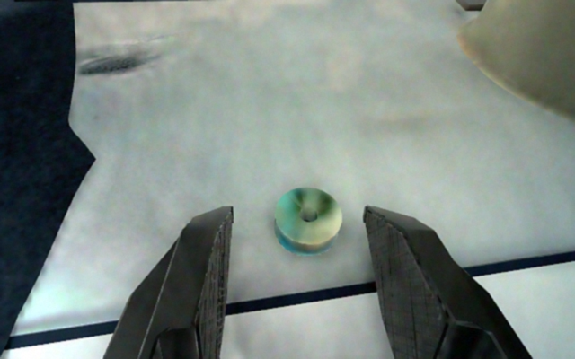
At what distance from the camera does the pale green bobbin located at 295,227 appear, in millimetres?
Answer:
about 109 millimetres
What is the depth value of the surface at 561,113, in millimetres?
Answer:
about 165 millimetres
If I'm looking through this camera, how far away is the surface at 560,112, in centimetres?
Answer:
about 16.5 centimetres
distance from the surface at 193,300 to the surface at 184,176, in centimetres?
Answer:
about 7.4 centimetres
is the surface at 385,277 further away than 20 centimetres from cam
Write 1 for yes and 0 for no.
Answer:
0
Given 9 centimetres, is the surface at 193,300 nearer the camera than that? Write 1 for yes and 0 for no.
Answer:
1
